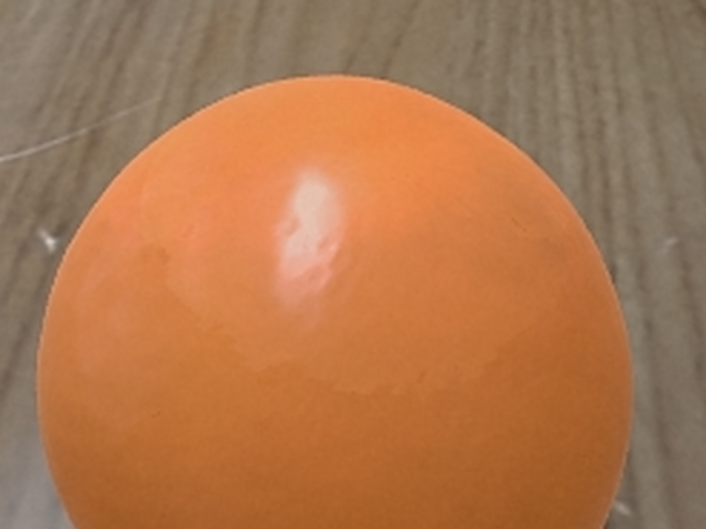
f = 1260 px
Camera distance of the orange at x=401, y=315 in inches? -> ~5.1 inches
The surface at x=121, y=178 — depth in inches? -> ~6.0 inches
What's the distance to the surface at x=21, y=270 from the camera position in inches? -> ~8.7 inches
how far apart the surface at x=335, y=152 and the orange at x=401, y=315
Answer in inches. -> ~0.8 inches
